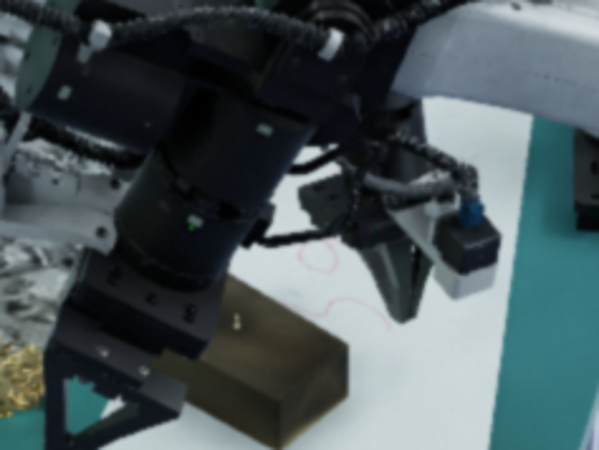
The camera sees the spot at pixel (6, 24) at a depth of 211 cm.
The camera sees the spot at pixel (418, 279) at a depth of 177 cm.
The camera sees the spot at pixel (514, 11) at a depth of 117 cm.
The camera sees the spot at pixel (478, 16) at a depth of 117 cm.
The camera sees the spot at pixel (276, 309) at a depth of 179 cm.
